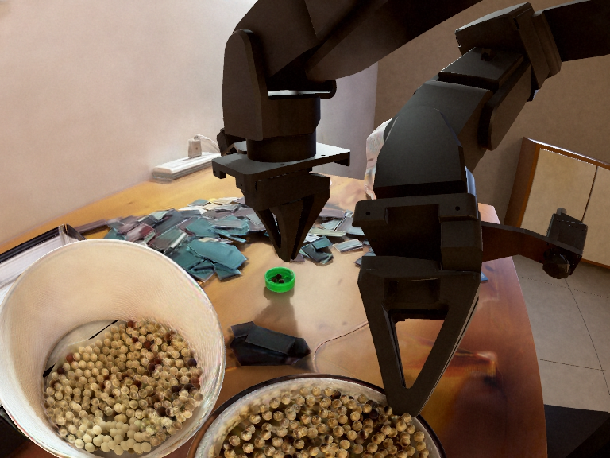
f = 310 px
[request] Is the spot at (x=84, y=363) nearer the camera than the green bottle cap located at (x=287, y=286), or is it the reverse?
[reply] the spot at (x=84, y=363)
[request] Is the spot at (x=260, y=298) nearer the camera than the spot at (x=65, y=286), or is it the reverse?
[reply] the spot at (x=65, y=286)
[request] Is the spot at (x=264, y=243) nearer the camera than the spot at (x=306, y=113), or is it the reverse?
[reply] the spot at (x=306, y=113)
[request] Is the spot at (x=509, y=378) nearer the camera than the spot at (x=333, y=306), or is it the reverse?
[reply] the spot at (x=509, y=378)
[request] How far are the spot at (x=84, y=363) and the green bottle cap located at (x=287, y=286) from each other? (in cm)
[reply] 18.9 cm
